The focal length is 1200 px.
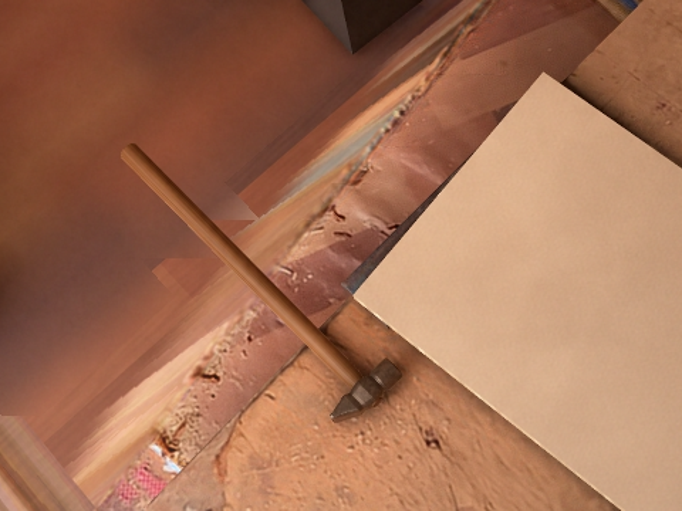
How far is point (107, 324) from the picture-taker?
113.8 cm

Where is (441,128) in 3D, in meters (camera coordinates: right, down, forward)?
(0.097, -0.123, 1.162)

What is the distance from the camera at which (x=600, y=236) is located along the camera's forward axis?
961 millimetres

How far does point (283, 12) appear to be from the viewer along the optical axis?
4.013 feet

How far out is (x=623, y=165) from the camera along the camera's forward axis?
0.977m

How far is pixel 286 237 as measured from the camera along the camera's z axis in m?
1.143

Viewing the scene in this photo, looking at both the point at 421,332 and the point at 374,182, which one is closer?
the point at 421,332

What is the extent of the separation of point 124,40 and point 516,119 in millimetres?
450

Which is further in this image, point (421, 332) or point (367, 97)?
point (367, 97)

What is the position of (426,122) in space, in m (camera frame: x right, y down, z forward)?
(0.084, -0.129, 1.166)

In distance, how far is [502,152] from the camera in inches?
38.94

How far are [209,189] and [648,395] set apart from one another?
473 mm

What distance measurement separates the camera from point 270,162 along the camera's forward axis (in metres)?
1.170

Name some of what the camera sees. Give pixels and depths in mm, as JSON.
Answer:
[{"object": "beige wooden board", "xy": [623, 365], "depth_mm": 929}, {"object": "hammer", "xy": [353, 403], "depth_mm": 938}]

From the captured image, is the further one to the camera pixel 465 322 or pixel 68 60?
pixel 68 60

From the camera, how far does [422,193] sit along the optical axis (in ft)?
3.747

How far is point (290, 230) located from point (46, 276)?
0.241 metres

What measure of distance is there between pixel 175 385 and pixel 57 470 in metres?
0.131
